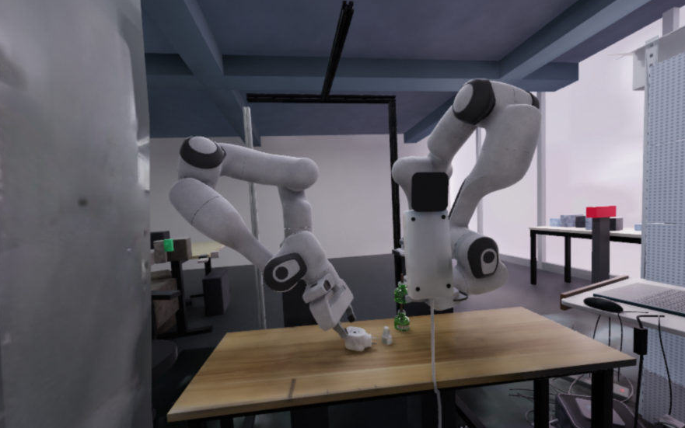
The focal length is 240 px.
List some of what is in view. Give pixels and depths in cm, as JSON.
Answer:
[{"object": "laptop", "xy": [621, 294], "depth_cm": 96.9}, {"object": "black rounded-square block", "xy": [435, 198], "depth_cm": 48.0}, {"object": "white mosquito repellent heater", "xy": [352, 342], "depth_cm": 60.2}, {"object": "white power strip", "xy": [422, 276], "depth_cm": 48.3}]

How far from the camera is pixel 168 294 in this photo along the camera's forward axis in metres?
1.10

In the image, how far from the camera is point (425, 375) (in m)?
0.51

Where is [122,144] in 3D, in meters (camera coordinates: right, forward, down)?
(-0.628, 0.650, -0.195)

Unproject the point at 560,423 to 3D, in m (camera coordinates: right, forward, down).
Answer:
(0.994, 1.113, 0.970)

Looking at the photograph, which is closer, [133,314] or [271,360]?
[271,360]

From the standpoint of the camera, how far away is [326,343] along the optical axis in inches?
25.32

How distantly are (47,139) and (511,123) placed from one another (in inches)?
38.81

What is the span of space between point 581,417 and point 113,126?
202.9 centimetres

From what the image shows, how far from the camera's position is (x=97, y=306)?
55.6 cm

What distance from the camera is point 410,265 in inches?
18.95

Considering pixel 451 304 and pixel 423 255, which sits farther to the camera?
pixel 451 304

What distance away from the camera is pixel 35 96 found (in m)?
0.43

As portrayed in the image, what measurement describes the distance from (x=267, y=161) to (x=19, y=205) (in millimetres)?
541

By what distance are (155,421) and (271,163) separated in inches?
59.39

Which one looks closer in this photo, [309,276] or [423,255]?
[423,255]

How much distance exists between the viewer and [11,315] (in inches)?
14.84

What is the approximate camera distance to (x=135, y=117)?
705 mm
